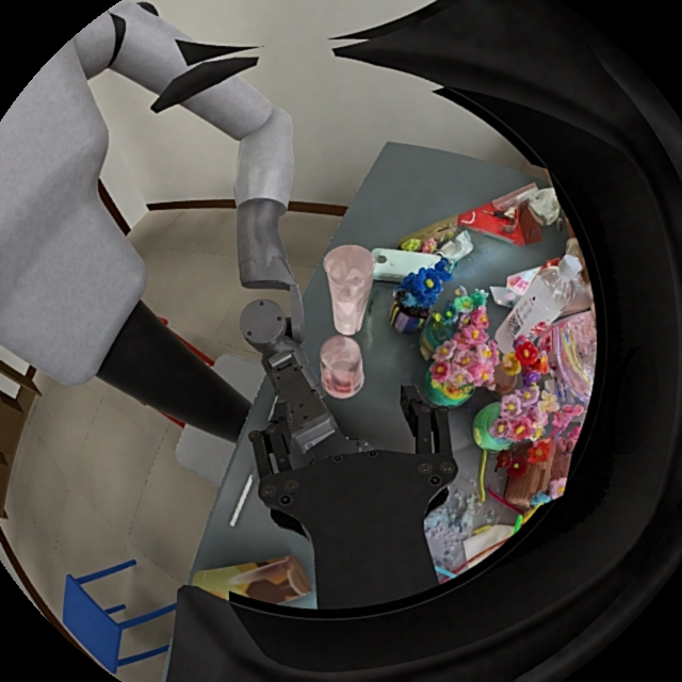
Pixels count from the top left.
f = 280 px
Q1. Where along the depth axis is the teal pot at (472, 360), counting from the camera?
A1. 0.329 m

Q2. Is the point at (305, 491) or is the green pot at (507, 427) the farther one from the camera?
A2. The green pot at (507, 427)

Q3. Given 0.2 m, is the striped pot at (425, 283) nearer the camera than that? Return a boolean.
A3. False

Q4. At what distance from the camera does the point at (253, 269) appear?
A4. 0.332 m

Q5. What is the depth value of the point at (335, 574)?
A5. 0.073 m

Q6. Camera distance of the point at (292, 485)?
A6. 0.109 m

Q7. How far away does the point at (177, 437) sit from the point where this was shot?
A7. 1.125 m

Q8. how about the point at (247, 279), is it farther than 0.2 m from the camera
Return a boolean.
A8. True

